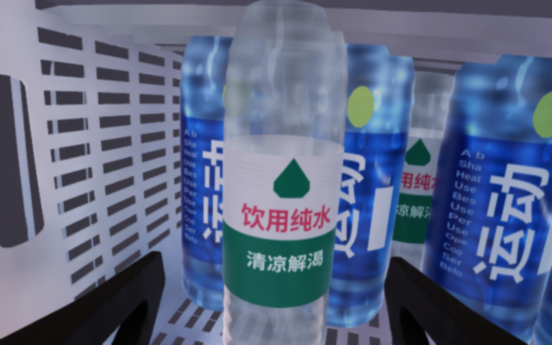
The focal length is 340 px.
Q: distance between the clear water bottle located at x=276, y=72 and the full white basket located at x=36, y=294 (centimetres)? Return JSON. Answer: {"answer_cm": 17.3}
Find the depth of pixel x=417, y=341. Measure in centimetres. Return JSON. Answer: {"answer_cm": 9.5}
What's the camera depth reading for the full white basket located at x=36, y=294 (centimetres)? Return JSON. Answer: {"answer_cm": 18.2}
Would you say pixel x=349, y=215 is behind the clear water bottle located at x=276, y=72, depth-wise, from the camera's view? Return JSON. Answer: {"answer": true}
So how far away from us is pixel x=498, y=254 in this picture (centimetres)? Return JSON. Answer: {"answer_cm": 18.3}
Judging from the image, how far is pixel x=116, y=198 from pixel x=349, y=215 (centimetres)? Return JSON. Answer: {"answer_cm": 15.0}
Which would the camera see as farther away: pixel x=533, y=156 or pixel x=116, y=198? Return JSON. Answer: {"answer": "pixel x=116, y=198"}
